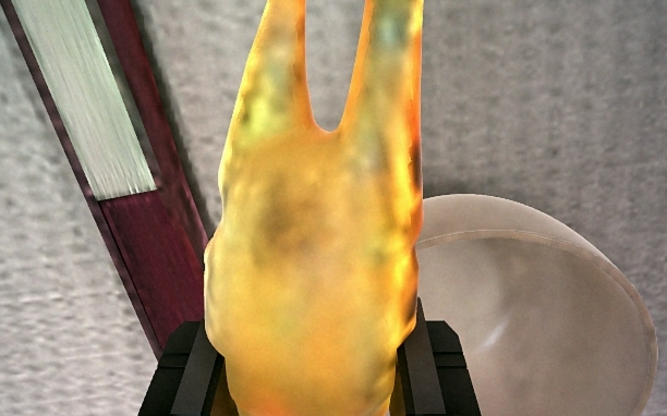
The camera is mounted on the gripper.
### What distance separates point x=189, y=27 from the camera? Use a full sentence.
Looking through the camera, point x=189, y=27 is about 216 mm away.

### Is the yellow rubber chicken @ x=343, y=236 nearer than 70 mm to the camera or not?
no

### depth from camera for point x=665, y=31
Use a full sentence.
In camera coordinates, point x=665, y=31 has a depth of 218 mm.

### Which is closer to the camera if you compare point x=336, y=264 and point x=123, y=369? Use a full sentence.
Of point x=336, y=264 and point x=123, y=369, the lower depth value goes to point x=336, y=264.

